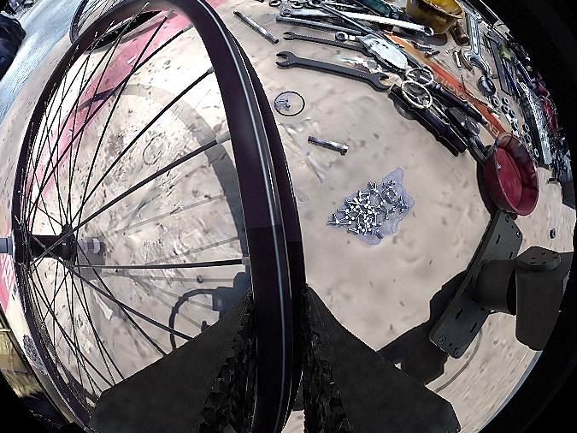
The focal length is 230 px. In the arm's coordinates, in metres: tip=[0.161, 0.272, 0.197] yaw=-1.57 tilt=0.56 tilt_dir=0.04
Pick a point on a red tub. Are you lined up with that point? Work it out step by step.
Red tub: at (510, 192)
Spot straight below the gripper: (287, 264)
Offset right in the image ≈ 0.339 m
Offset up in the image ≈ 0.080 m
Image right, in the arm's axes = (cos(yaw), sin(yaw)) = (cos(-1.57), sin(-1.57)) = (0.001, -1.000)
Image up, in the arm's axes = (-sin(yaw), cos(yaw)) = (1.000, 0.001)
Move = offset right × image right + offset up × image up = 0.339 × (0.001, -1.000) + 0.080 × (1.000, 0.001) = (0.080, -0.339) m
Target = tip + move = (0.161, 0.272) + (0.080, -0.339) = (0.241, -0.067) m
Distance to move = √(0.080² + (-0.339)²) = 0.348 m
Lined up (within 0.02 m)? 0.348 ≥ 0.02, so no
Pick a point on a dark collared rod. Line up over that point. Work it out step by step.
Dark collared rod: at (468, 109)
Spot straight below the gripper: (287, 264)
Offset right in the image ≈ 0.261 m
Offset up in the image ≈ 0.199 m
Image right, in the arm's axes = (cos(yaw), sin(yaw)) = (cos(-1.57), sin(-1.57)) = (0.001, -1.000)
Image up, in the arm's axes = (-sin(yaw), cos(yaw)) = (1.000, 0.001)
Move = offset right × image right + offset up × image up = 0.261 × (0.001, -1.000) + 0.199 × (1.000, 0.001) = (0.199, -0.261) m
Target = tip + move = (0.161, 0.272) + (0.199, -0.261) = (0.360, 0.011) m
Distance to move = √(0.199² + (-0.261)²) = 0.328 m
Lined up already (within 0.02 m)? 0.328 ≥ 0.02, so no
